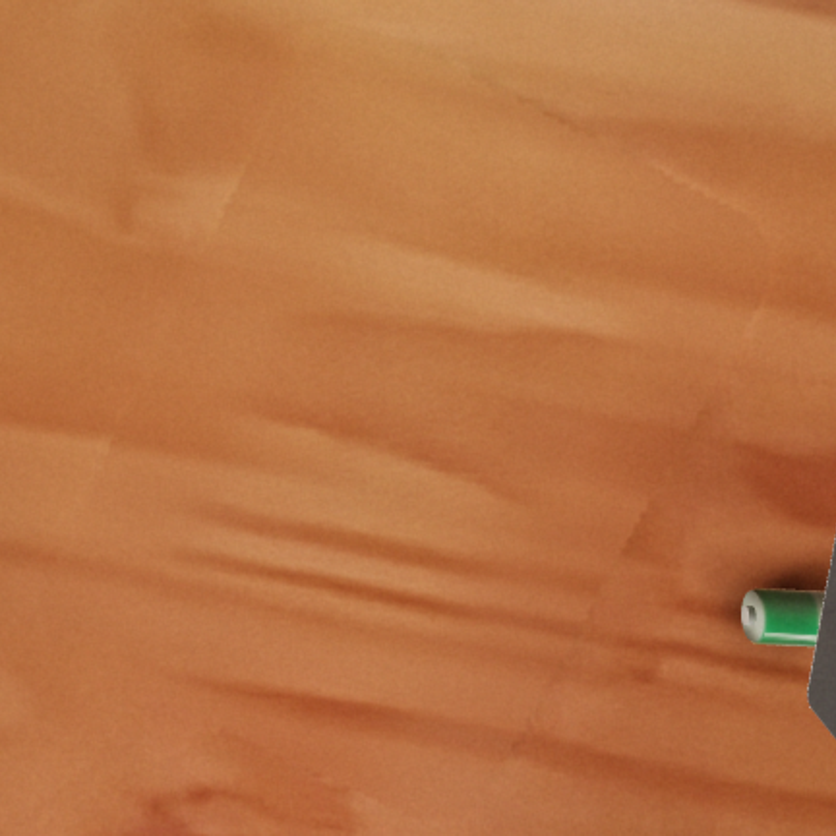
side offset from the gripper to pixel (x=43, y=804)	left by 2 in
TCP to pixel (x=43, y=804) along tool axis	4 in
distance from fingertips to pixel (x=502, y=57)	6 in
